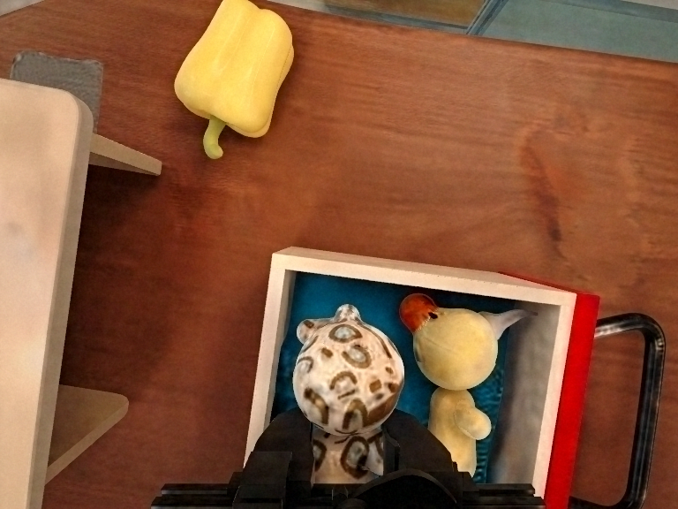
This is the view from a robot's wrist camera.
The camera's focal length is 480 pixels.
Work out how far the yellow bell pepper @ (213, 72) is from the camera's viewpoint. In mm, please. Answer: 212 mm
So how far away from us is the leopard print toy @ (342, 388) in this picture (mm)? Answer: 140 mm
How far away from the viewer does the pale yellow toy @ (451, 351) sit (mm)? Answer: 179 mm
